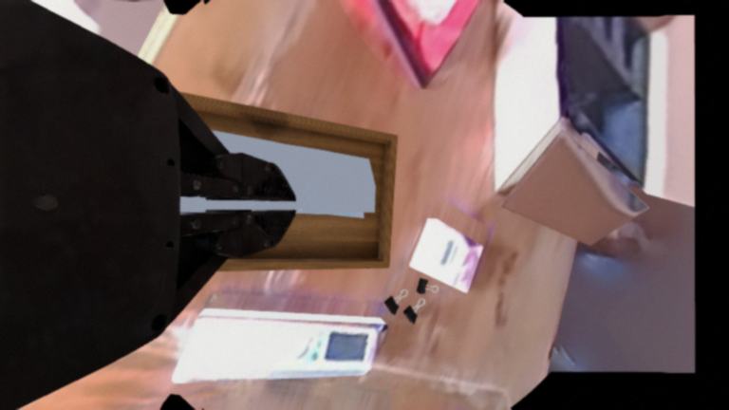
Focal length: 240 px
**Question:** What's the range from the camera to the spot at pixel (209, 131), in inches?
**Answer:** 4.3 in.

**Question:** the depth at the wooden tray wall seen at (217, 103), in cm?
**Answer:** 22.1 cm.

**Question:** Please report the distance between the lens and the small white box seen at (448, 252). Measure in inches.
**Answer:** 12.7 in.

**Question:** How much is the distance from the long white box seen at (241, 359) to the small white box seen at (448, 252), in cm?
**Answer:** 26.7 cm.

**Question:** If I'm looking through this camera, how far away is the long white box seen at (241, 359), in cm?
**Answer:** 23.4 cm.

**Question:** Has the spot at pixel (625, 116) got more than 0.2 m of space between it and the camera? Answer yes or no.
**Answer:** Yes.

